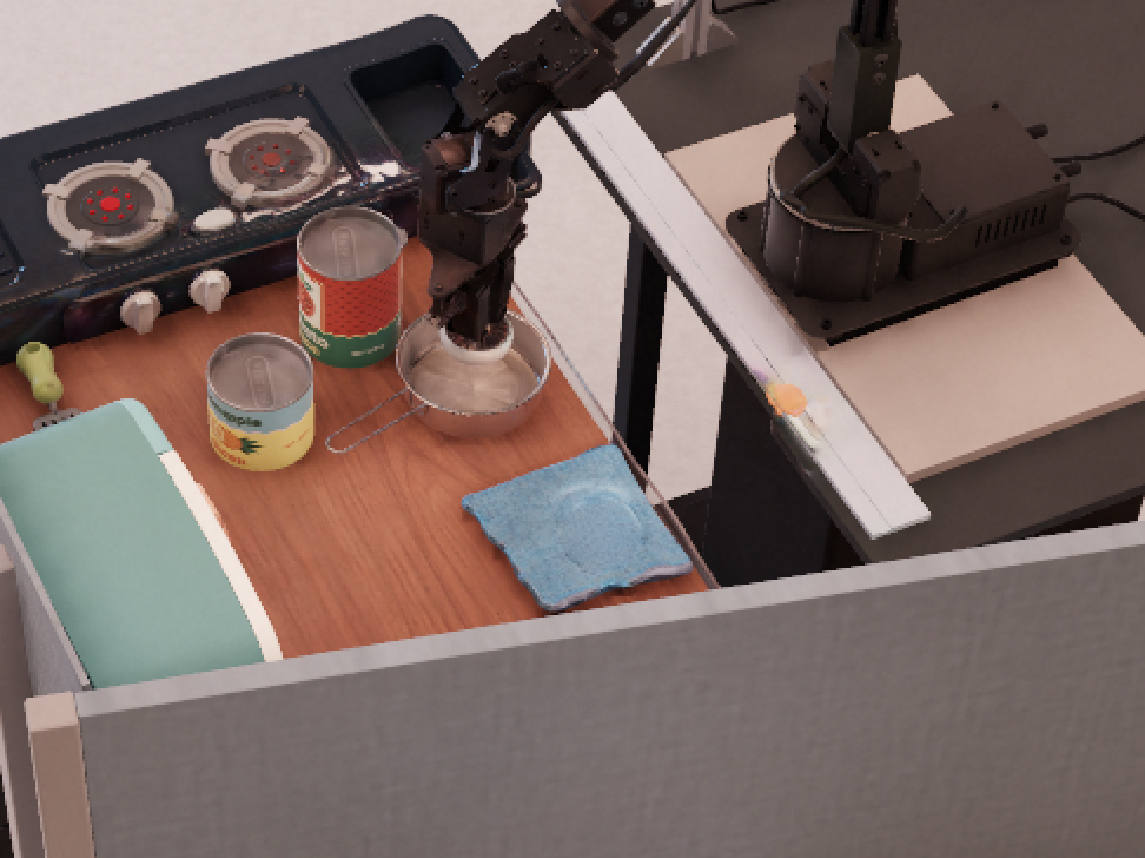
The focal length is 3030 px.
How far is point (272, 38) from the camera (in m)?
3.249
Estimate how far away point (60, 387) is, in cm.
189.6
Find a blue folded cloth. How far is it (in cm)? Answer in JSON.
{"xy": [583, 550], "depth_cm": 181.7}
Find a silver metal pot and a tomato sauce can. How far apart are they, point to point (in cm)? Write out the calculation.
Silver metal pot: at (420, 361), depth ≈ 193.3 cm
Tomato sauce can: at (352, 335), depth ≈ 190.7 cm
Difference across the image ≈ 4.6 cm
Depth difference = 193.3 − 190.7 = 2.6 cm
Total distance = √(difference across the image² + depth difference²) = √(4.6² + 2.6²) = 5.3 cm
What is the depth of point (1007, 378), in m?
1.927
